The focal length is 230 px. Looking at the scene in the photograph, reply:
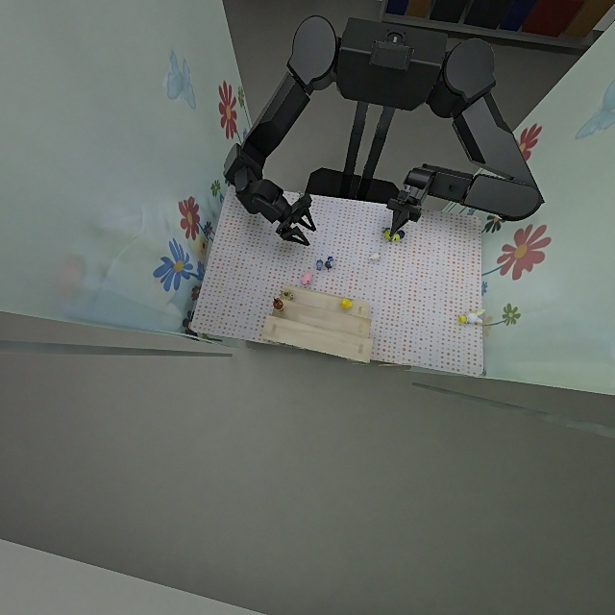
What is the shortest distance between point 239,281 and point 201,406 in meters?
1.028

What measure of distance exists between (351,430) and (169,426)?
1.120 meters

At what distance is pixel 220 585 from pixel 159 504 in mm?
540

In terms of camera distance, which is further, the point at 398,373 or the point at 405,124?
the point at 405,124

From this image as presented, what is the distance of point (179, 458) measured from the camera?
138.3cm

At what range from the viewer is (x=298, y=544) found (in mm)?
1286

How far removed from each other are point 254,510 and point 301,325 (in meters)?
1.344

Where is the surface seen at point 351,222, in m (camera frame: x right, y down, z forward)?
(0.169, -0.329, 0.892)

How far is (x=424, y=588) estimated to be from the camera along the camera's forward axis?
1.239 metres

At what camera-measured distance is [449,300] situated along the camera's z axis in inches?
32.36

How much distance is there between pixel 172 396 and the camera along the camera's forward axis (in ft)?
4.788

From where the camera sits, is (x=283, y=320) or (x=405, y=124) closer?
(x=283, y=320)

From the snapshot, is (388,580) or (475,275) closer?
(475,275)

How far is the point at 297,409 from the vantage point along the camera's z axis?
4.715ft

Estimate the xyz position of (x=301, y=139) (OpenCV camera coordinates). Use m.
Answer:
(-0.051, -1.370, 1.881)

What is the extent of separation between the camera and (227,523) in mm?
1310

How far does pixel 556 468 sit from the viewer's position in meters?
1.358
